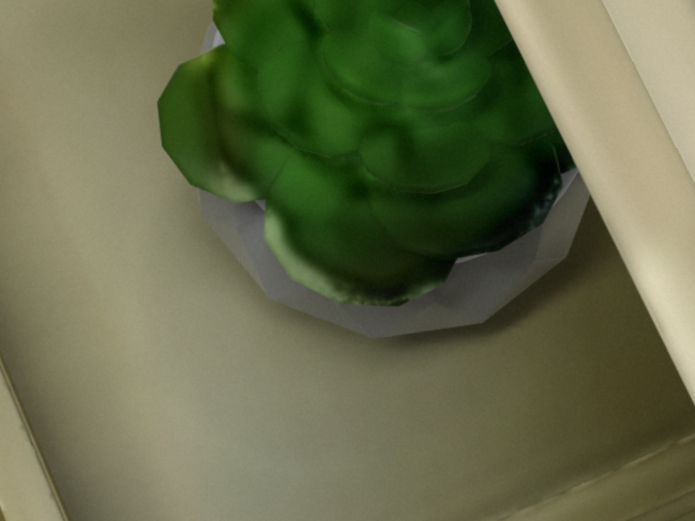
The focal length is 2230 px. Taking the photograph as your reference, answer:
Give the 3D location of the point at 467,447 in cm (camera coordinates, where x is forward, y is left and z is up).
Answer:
(35.9, -1.9, -3.0)

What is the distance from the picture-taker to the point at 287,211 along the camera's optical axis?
1.011 feet

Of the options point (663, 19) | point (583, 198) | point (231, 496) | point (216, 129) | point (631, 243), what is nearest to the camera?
point (631, 243)

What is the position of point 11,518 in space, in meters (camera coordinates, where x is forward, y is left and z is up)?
(0.311, 0.047, -0.036)

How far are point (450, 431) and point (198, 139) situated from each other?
76mm

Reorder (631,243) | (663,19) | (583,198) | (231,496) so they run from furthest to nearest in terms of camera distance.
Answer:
(231,496) > (583,198) > (663,19) > (631,243)

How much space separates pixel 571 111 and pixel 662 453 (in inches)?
6.15

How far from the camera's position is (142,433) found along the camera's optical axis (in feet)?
1.18

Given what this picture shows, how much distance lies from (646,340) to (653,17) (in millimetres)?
186

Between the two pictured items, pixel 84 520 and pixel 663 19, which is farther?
pixel 84 520

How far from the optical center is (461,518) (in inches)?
14.03

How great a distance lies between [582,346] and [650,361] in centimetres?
1.1

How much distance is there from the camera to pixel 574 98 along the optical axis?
0.17 metres

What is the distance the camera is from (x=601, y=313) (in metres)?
0.37

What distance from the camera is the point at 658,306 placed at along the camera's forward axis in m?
0.17

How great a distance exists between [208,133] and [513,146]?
0.140 ft

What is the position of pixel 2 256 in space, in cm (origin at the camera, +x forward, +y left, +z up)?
(36.5, 5.6, 0.1)

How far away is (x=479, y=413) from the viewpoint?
14.21 inches

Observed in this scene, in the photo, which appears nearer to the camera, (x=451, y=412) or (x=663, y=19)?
(x=663, y=19)

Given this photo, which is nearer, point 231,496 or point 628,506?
point 628,506

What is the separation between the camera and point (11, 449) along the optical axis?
1.029 feet

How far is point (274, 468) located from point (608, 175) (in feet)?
0.65

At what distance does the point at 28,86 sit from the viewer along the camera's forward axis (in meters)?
0.37
